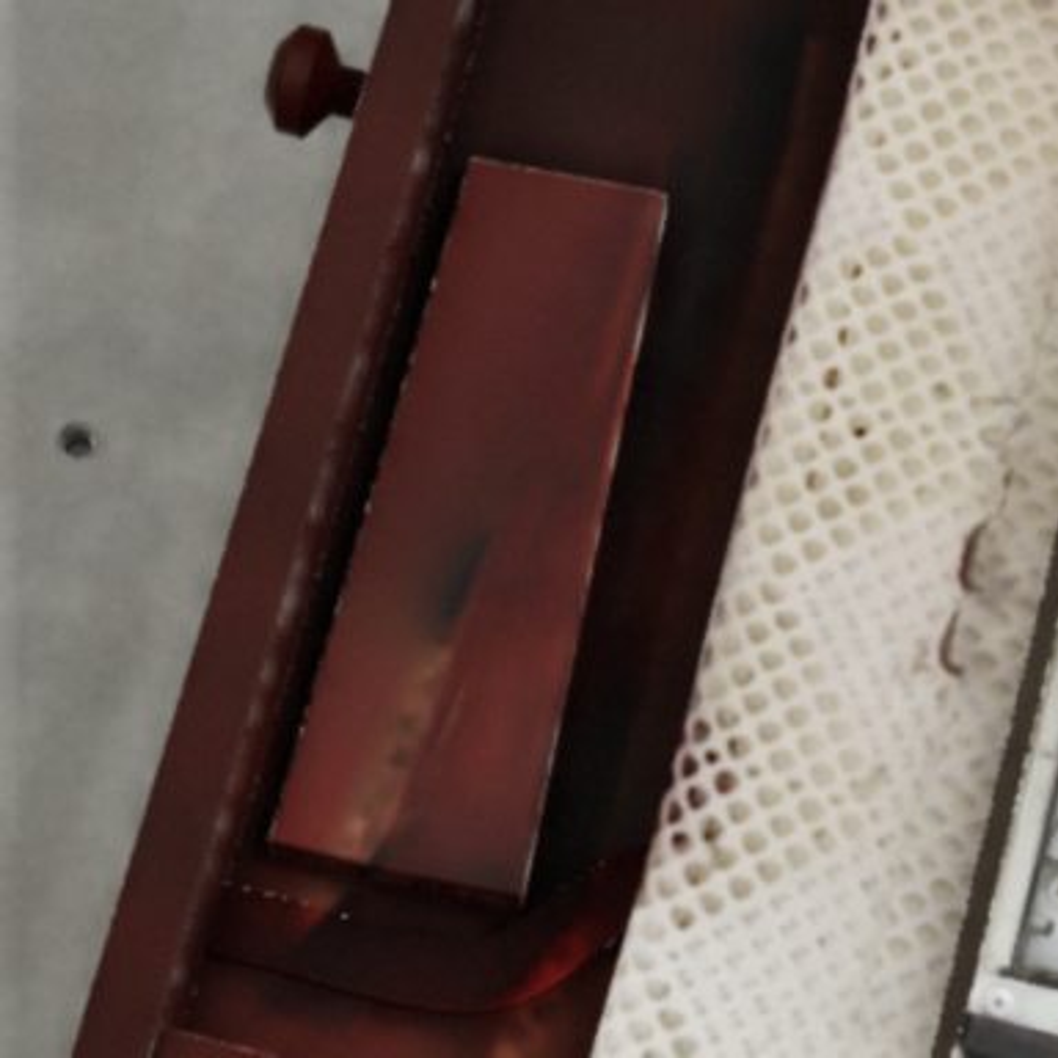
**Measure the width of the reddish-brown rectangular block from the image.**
5.2 cm

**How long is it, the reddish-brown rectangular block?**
17.1 cm

